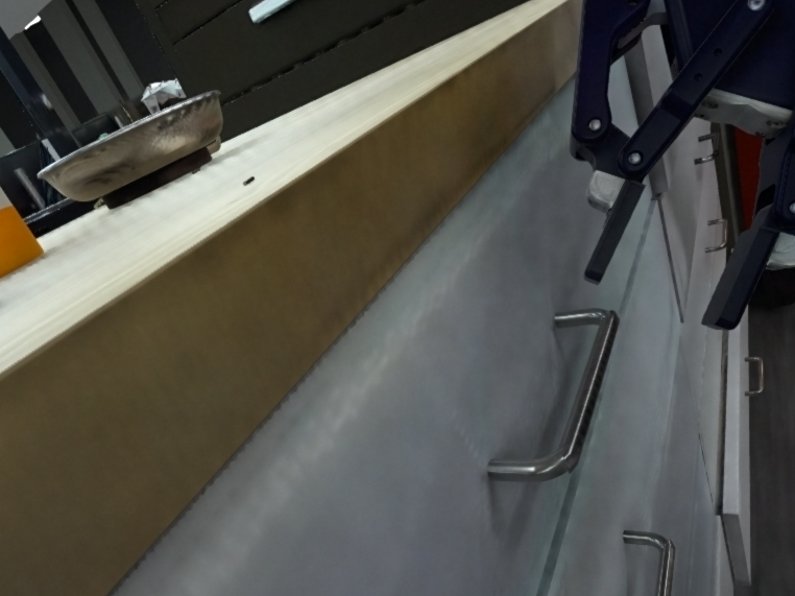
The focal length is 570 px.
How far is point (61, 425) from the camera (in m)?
0.084
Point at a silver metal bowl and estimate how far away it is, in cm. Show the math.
Location: (113, 166)
Opposite edges: (62, 195), (223, 119)
Size in pixels = √((223 − 62)² + (195 − 119)²) = 178 px
True size ≈ 12.5 cm
Distance = focal length × true size ÷ size in pixels = 570 × 12.5 ÷ 178 = 40.0 cm
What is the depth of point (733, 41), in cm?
19.2
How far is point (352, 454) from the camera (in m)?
0.143
